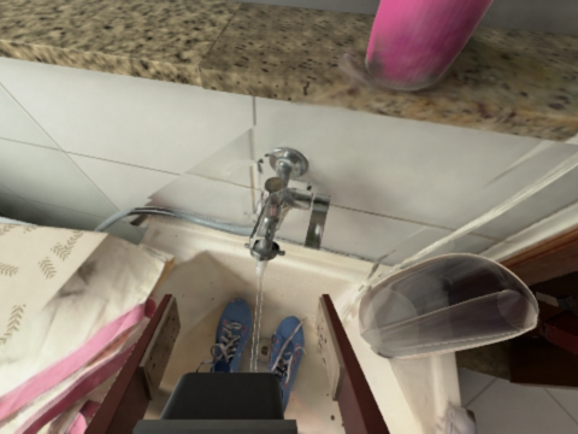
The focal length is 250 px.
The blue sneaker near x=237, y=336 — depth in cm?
58.0cm
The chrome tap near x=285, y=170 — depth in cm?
29.6cm
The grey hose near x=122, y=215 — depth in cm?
48.2cm
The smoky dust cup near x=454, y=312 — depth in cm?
24.3cm
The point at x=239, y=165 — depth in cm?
33.5cm
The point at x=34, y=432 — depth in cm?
29.1cm
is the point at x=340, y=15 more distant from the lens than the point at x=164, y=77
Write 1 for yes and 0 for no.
1
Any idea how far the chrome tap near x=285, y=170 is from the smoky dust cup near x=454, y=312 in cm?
21.3cm
